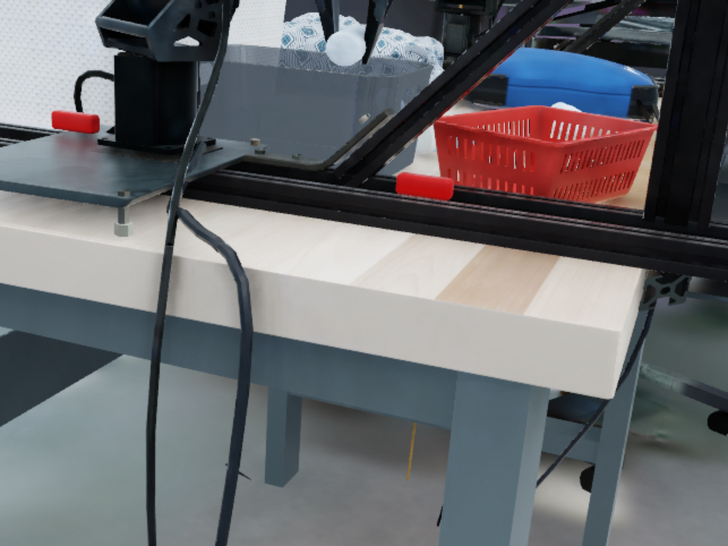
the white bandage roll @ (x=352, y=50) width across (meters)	0.031
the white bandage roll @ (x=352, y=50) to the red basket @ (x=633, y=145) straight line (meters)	0.223
